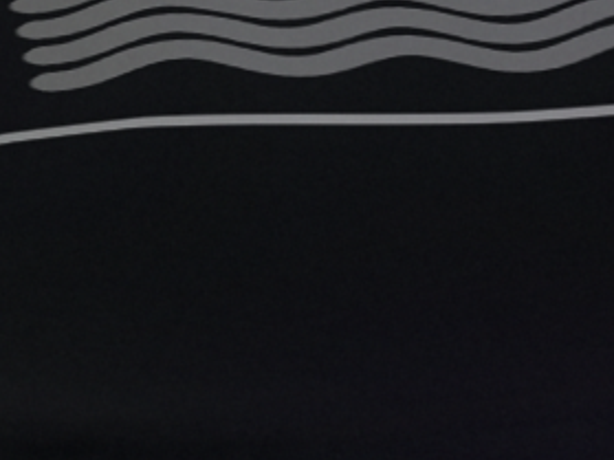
1. the depth at the spot at x=113, y=447, in mm?
~543mm
2. How far would I have to move to get from the spot at x=496, y=252 to the spot at x=251, y=97 in a straight line, in mm?
~28mm
3. What is the true 3D distance from the spot at x=190, y=113 to the spot at x=78, y=223, in mm?
~19mm
4. Estimate the true distance between the spot at x=432, y=436 and the spot at x=113, y=447. (in mm)
~27mm
5. depth from camera for the spot at x=432, y=436
(in mm)
~548mm
6. Report the depth value at the spot at x=78, y=223. (in mm)
~558mm
